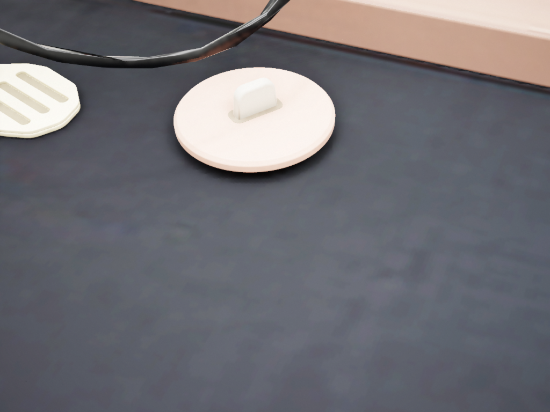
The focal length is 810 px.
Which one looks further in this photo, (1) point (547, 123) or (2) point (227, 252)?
(1) point (547, 123)

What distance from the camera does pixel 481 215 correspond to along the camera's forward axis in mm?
445

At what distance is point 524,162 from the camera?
0.476 meters

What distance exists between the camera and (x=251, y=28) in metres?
0.444

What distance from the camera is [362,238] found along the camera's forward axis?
17.11 inches

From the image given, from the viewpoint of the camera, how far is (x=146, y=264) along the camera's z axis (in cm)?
42.6

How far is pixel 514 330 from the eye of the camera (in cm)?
38.7

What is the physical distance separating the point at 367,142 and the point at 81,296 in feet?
0.637

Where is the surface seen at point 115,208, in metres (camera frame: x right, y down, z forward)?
(-0.090, 0.001, 0.458)

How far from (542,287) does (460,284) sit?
4.1 cm

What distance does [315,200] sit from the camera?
45.8cm

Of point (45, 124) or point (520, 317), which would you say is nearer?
point (520, 317)

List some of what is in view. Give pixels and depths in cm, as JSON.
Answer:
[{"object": "pink pot lid", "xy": [231, 114], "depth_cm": 49.3}]

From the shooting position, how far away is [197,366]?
378 mm

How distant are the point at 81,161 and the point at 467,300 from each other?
240 millimetres

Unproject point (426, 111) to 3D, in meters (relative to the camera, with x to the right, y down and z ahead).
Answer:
(0.096, -0.060, 0.515)

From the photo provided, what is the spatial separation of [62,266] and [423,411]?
0.199 metres

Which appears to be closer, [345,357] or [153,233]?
[345,357]
